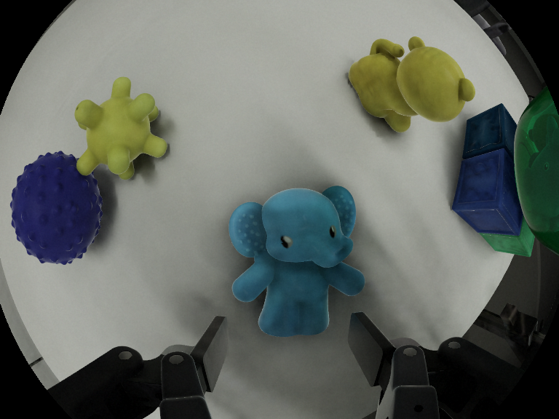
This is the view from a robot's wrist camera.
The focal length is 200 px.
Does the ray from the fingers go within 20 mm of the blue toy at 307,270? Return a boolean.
False

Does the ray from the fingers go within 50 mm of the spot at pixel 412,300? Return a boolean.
False

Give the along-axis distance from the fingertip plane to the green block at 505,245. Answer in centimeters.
1.2 cm.

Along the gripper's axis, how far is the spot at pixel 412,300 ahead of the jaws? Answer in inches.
1.4 in.

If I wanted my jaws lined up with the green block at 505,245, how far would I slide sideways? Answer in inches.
8.8 in right.

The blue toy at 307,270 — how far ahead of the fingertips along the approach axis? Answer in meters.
0.007 m.

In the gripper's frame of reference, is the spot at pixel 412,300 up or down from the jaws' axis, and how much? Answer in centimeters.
1.0 cm down.

